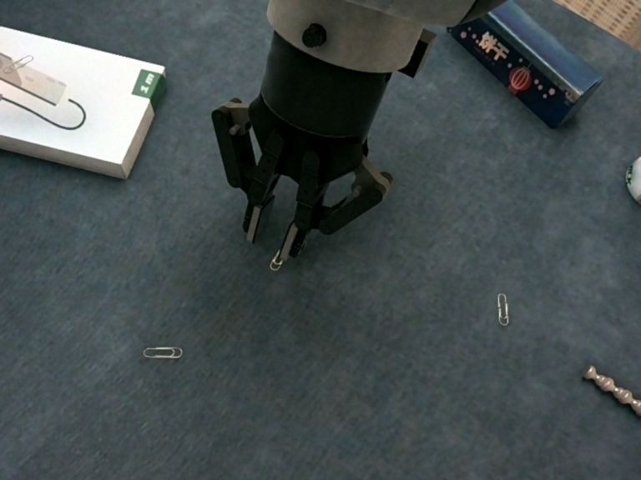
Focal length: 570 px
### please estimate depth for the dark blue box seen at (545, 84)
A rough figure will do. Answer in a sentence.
Relative to the camera, the dark blue box seen at (545, 84) sits at a depth of 55 cm.

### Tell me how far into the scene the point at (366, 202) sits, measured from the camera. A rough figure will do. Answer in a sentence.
The z-distance from the camera to the point at (366, 202) is 38 cm.

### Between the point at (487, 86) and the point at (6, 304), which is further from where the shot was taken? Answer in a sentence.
Of the point at (6, 304) and the point at (487, 86), the more remote from the camera is the point at (487, 86).

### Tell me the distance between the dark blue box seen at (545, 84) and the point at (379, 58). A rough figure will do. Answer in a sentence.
The straight-line distance between the dark blue box seen at (545, 84) and the point at (379, 58) is 31 cm.

